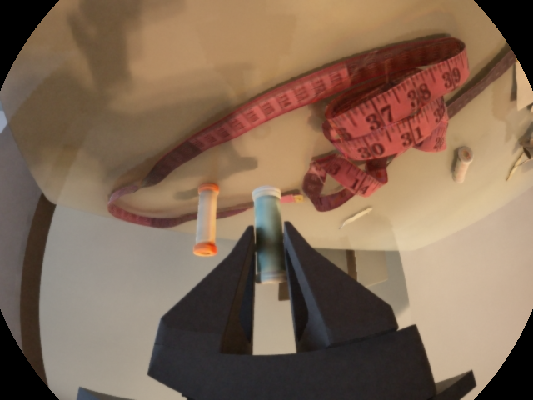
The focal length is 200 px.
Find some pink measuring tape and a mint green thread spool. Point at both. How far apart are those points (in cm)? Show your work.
Pink measuring tape: at (377, 135), depth ≈ 8.5 cm
Mint green thread spool: at (269, 227), depth ≈ 10.9 cm
Gap in the image plane ≈ 7.2 cm
Depth gap = 10.9 - 8.5 = 2.4 cm
Straight-line distance = sqrt(gap in the image plane^2 + depth gap^2) = sqrt(7.2^2 + 2.4^2) = 7.6 cm
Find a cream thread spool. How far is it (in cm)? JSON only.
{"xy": [210, 189], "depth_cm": 15.8}
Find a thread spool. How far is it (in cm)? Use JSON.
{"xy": [463, 153], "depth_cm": 13.1}
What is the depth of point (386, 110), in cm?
7.4
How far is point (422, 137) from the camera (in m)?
0.08
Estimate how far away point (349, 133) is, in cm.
8.9
